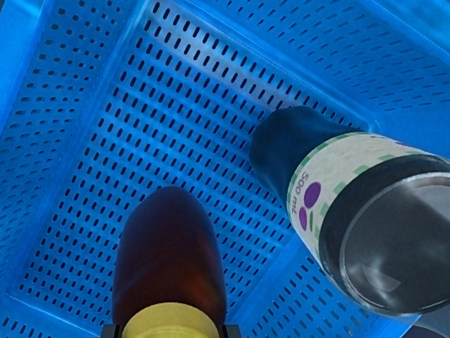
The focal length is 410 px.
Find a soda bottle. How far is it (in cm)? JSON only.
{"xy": [384, 191], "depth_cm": 13.5}
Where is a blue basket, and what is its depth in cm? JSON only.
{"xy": [414, 66], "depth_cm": 21.3}
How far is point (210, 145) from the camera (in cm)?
30.3
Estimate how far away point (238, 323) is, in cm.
35.9
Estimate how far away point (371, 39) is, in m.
0.211
